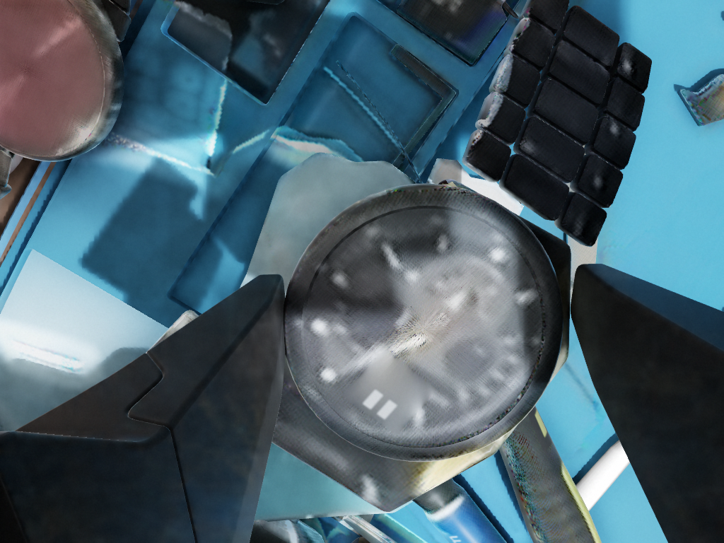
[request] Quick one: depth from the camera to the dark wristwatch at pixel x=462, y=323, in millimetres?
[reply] 104 millimetres
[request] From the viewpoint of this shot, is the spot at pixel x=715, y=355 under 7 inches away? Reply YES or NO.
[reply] YES
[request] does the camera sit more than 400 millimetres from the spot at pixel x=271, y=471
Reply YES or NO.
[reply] NO
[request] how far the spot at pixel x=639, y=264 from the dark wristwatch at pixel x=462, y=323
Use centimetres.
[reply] 7.8 centimetres
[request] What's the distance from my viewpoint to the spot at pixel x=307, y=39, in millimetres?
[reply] 154 millimetres
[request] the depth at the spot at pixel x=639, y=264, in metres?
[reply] 0.160 metres
